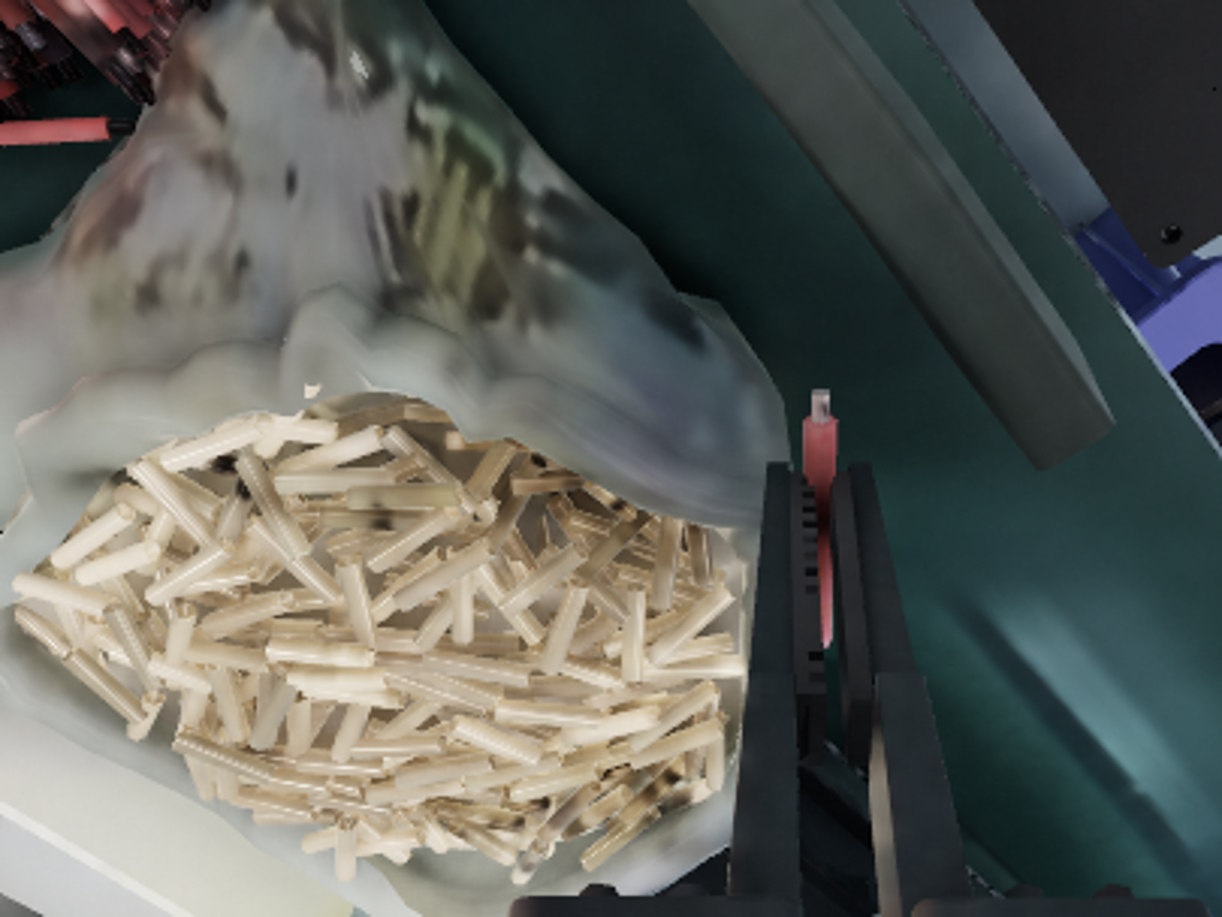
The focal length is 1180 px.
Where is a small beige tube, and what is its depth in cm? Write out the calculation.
Position in the image: (98, 683)
Opposite edges: (66, 651), (144, 719)
Size in the image = √((144 − 66)² + (719 − 651)²) = 103 px
True size ≈ 2.2 cm
Distance = focal length × true size / size in the image = 1180 × 2.2 / 103 = 25.2 cm
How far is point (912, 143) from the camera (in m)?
0.22
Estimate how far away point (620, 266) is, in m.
0.25
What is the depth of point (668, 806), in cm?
26.8
